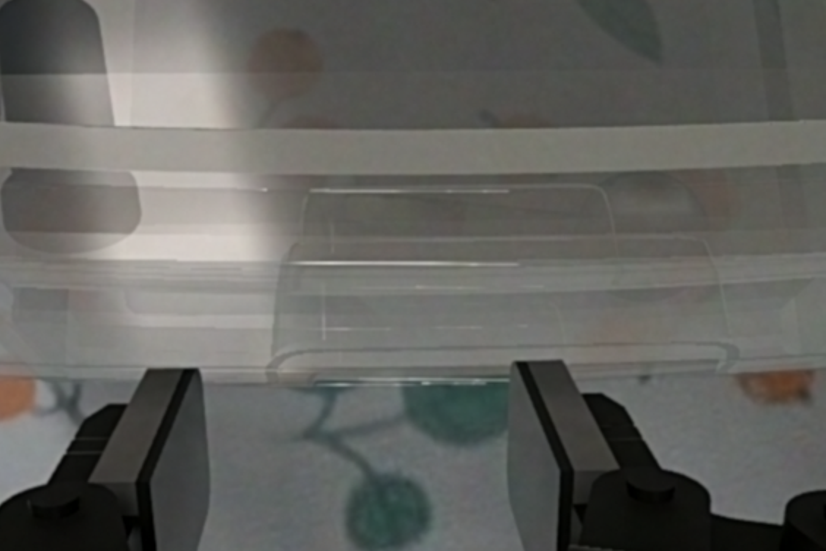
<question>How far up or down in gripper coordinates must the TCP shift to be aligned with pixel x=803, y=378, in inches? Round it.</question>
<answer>2 down</answer>
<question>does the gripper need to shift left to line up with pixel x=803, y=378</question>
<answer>Nope</answer>
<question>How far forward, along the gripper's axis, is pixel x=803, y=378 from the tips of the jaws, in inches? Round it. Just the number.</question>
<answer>6</answer>
